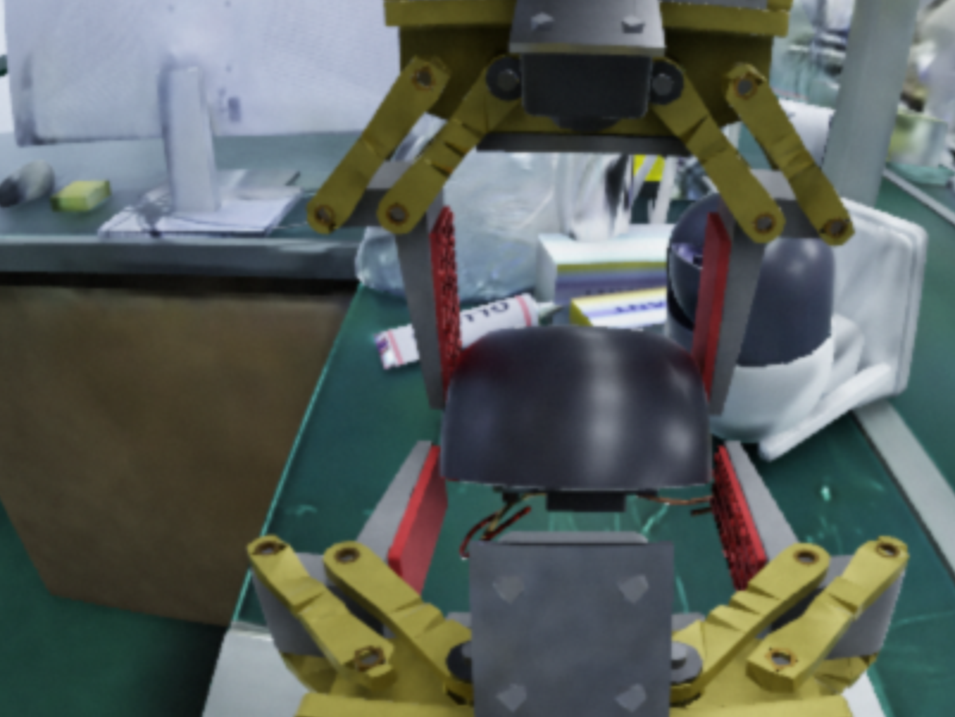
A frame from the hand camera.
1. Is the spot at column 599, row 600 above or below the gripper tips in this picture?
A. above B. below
B
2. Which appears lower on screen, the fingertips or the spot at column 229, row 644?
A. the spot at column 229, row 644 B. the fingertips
A
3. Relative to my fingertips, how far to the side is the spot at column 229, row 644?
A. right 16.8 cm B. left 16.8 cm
B
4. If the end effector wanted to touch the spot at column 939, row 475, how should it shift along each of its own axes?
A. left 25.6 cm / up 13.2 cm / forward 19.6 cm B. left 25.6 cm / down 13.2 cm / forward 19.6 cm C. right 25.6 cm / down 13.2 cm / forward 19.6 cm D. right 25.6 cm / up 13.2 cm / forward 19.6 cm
C
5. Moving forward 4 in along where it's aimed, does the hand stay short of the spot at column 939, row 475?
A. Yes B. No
A
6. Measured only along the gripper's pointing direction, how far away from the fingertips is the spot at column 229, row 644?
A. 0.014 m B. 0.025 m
B
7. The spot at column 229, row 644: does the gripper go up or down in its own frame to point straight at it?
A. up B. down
B
